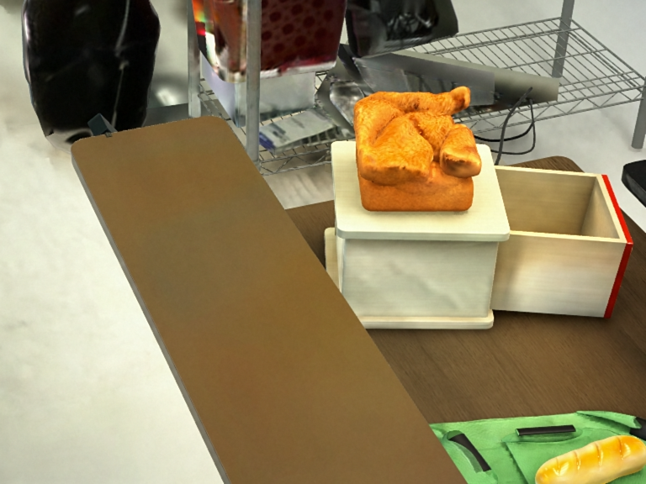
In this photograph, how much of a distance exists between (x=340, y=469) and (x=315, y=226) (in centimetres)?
47.9

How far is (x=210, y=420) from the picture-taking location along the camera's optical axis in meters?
0.943

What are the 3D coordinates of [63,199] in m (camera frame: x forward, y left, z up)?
(2.622, 0.506, 0.083)

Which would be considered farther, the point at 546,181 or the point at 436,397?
the point at 546,181

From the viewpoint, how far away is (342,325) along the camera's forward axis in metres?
1.030

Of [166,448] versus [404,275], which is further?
[166,448]

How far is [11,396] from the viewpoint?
2.161 meters

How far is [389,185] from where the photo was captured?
1.163m

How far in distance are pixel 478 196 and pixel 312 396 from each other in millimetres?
324

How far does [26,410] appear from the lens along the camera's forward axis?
7.007 ft

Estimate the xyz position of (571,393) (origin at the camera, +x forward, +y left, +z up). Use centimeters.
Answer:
(116.5, -21.5, -13.2)

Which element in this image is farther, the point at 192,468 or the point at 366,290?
the point at 192,468

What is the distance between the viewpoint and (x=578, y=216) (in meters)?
1.313

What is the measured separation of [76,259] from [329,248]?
124.7 centimetres

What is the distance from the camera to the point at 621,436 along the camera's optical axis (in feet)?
3.528

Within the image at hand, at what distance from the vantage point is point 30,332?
7.520 ft

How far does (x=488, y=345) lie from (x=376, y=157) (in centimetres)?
20.5

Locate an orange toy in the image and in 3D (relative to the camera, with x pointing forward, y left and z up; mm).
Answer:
(420,165), at (1154, -83, 66)
